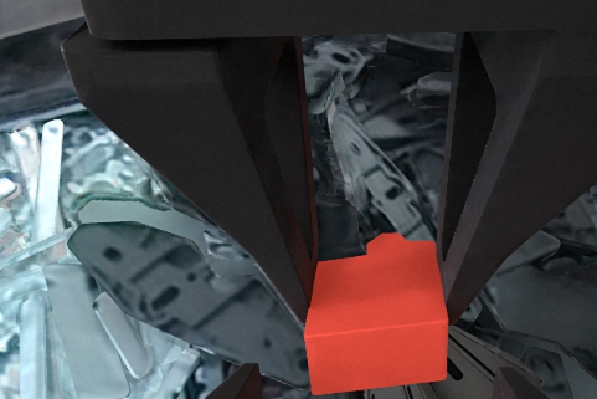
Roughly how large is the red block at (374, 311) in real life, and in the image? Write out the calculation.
True size: about 2.9 cm
Endpoints: (306, 319), (444, 303)
Size in pixels = sqrt((444 - 306)^2 + (319 - 303)^2) = 139 px
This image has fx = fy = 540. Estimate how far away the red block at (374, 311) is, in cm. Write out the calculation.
Distance = focal length * true size / size in pixels = 540 * 2.9 / 139 = 11.3 cm
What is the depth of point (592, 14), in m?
0.056
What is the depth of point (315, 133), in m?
0.258
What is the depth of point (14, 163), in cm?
26.9
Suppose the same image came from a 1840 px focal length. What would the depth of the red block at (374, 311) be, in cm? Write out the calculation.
Distance = focal length * true size / size in pixels = 1840 * 2.9 / 139 = 38.4 cm
